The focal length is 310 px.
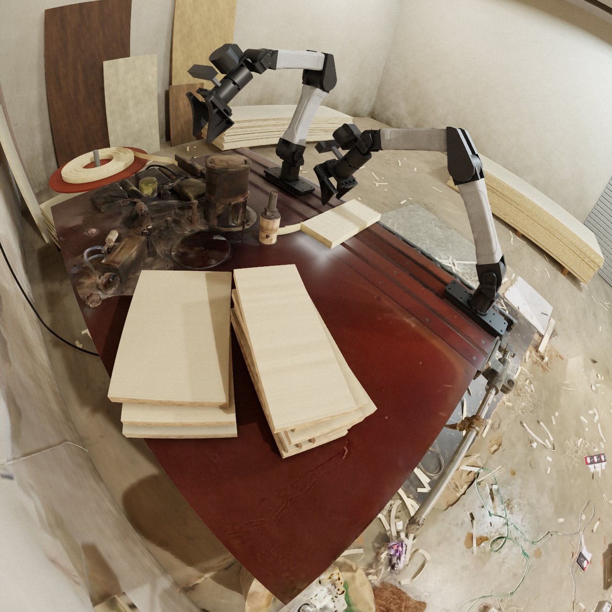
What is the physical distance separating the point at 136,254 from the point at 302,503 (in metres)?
0.58

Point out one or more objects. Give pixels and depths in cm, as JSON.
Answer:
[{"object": "cream plank", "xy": [278, 317], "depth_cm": 45.3}]

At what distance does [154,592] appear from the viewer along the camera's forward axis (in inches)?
23.01

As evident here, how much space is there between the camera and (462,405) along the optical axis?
1594 mm

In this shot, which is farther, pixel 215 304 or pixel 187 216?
pixel 187 216

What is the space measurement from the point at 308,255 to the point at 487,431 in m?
1.57

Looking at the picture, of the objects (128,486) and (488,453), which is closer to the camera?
(128,486)

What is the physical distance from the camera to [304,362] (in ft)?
1.34

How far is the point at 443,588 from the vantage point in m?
0.90

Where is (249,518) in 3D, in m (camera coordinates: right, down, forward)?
(-0.079, 0.296, 0.352)

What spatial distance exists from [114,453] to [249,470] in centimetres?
115.8

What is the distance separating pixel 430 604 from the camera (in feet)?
2.78

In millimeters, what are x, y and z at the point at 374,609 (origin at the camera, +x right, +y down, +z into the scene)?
(188, 830, 530)

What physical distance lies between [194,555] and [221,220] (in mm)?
1284

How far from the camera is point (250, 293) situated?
0.47m

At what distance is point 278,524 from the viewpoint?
353 mm

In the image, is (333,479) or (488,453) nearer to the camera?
(333,479)

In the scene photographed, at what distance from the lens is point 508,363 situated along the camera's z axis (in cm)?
69.4
